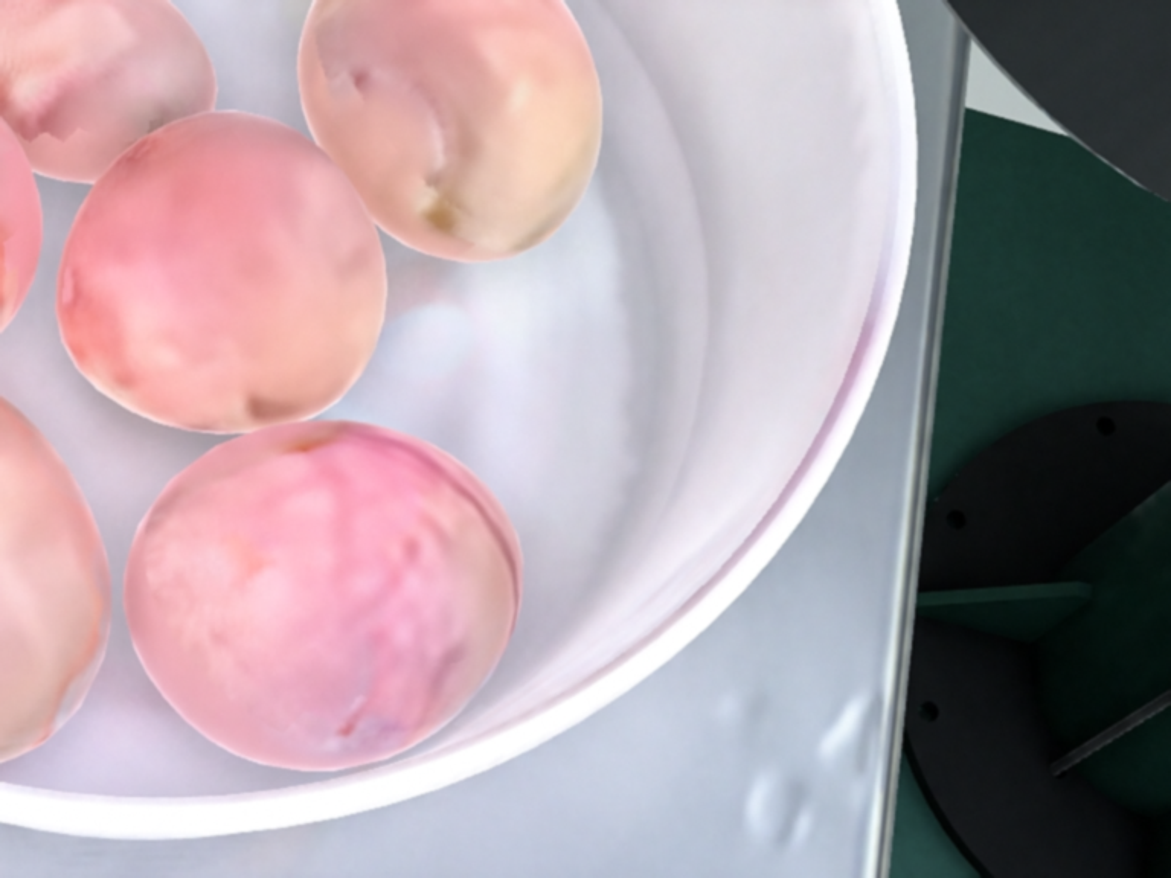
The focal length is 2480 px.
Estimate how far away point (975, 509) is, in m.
1.067
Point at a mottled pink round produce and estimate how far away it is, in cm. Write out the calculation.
Pixel: (272, 651)
Endpoints: (170, 705), (476, 475)
Apparent span = sqrt((476 - 170)^2 + (705 - 475)^2) = 383 px
Physical span: about 5.1 cm
Depth = focal length * physical span / apparent span = 2480 * 5.1 / 383 = 33.0 cm
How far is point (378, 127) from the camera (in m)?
0.352
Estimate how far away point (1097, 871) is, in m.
1.021
